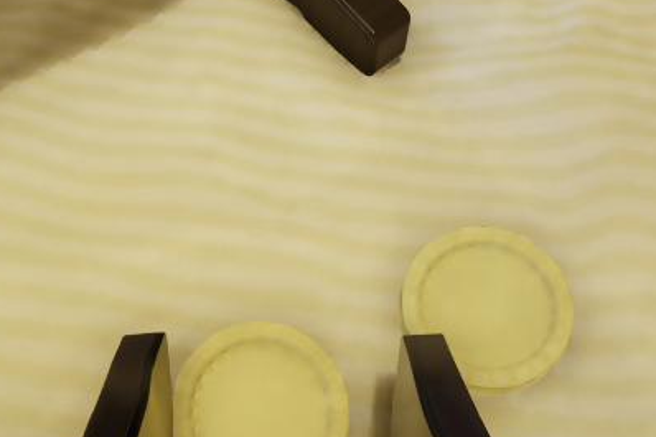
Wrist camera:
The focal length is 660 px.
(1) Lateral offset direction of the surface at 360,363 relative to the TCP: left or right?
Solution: right
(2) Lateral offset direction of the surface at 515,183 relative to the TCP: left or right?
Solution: right
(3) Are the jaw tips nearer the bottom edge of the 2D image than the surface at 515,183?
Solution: yes
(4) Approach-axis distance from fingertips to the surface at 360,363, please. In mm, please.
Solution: about 12 mm
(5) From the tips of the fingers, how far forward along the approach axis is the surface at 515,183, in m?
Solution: about 0.043 m
